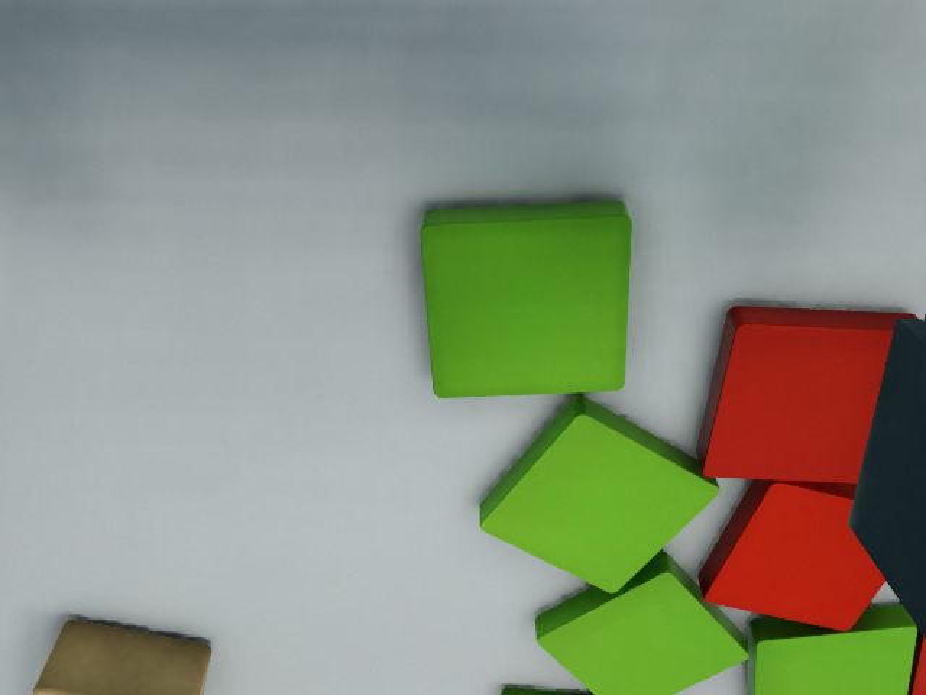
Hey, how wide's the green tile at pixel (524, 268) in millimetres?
26 mm
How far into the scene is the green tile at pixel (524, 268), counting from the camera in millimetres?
116 mm
